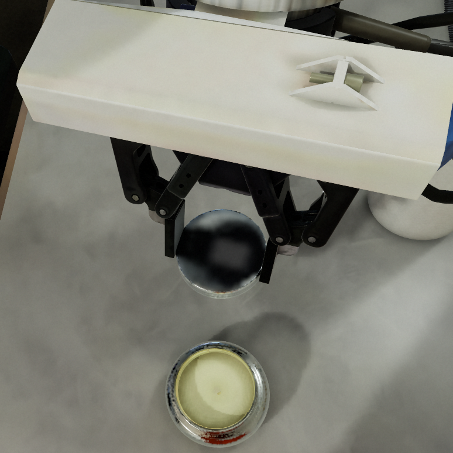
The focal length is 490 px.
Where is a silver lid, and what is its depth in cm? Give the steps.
Pixel: (210, 244)
Edge pixels: (210, 297), (229, 210)
Apparent size = √((229 − 210)² + (297 − 210)²) = 89 px
Real size ≈ 6.4 cm
Depth = focal length × real size / apparent size = 490 × 6.4 / 89 = 35.2 cm
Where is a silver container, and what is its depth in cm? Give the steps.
Pixel: (232, 408)
Edge pixels: (217, 340), (217, 447)
Apparent size = 447 − 340 = 107 px
Real size ≈ 7.8 cm
Depth = focal length × real size / apparent size = 490 × 7.8 / 107 = 35.7 cm
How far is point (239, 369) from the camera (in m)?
0.363
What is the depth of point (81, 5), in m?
0.166
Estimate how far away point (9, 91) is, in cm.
58.4
